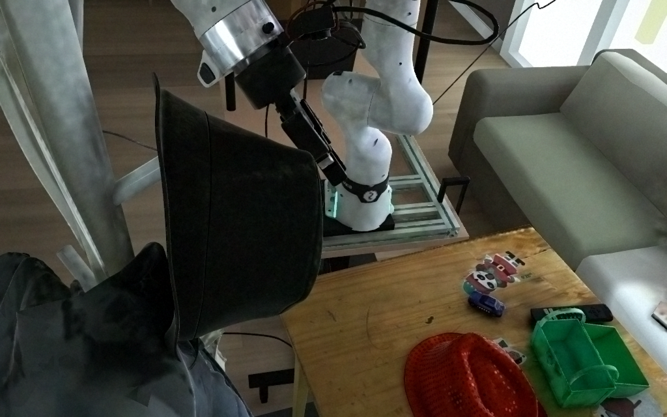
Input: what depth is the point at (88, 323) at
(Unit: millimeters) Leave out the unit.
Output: 409
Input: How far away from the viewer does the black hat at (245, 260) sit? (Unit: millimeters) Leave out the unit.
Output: 434
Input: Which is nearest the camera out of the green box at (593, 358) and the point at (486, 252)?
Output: green box at (593, 358)
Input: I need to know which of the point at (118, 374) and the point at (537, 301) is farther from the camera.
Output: point at (537, 301)
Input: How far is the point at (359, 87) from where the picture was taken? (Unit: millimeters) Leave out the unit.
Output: 1197
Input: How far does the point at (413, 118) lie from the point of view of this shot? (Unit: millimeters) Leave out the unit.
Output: 1177
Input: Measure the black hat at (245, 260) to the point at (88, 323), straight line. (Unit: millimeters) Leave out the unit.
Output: 122
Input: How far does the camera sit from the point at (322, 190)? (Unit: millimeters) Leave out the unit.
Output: 1293
